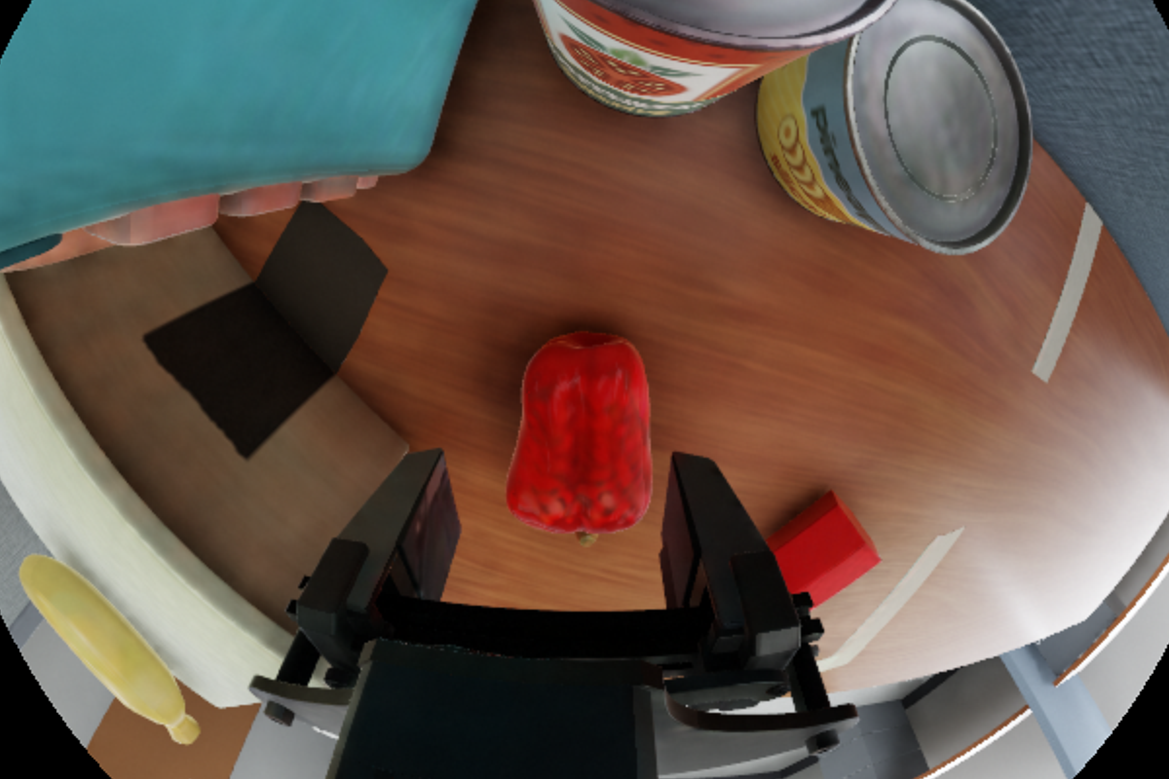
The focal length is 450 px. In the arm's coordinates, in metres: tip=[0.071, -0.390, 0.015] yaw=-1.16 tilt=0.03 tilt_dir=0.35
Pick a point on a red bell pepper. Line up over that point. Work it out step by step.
Red bell pepper: at (564, 487)
Spot straight below the gripper: (559, 458)
Gap right in the picture ≈ 0.001 m
Gap up in the picture ≈ -0.009 m
Picture right, in the arm's axes = (cos(yaw), sin(yaw)) = (cos(-1.16), sin(-1.16)) = (0.399, -0.917)
Picture up, in the arm's axes = (-sin(yaw), cos(yaw)) = (0.917, 0.399)
Move = gap right × picture right + gap up × picture up = 0.001 × (0.399, -0.917) + (-0.009) × (0.917, 0.399) = (-0.008, -0.005) m
New position = tip + move = (0.071, -0.390) + (-0.008, -0.005) = (0.063, -0.395) m
Length of the move = √((-0.008)² + (-0.005)²) = 0.009 m
Lined up before the move (within 0.02 m)? 0.009 < 0.02, so yes
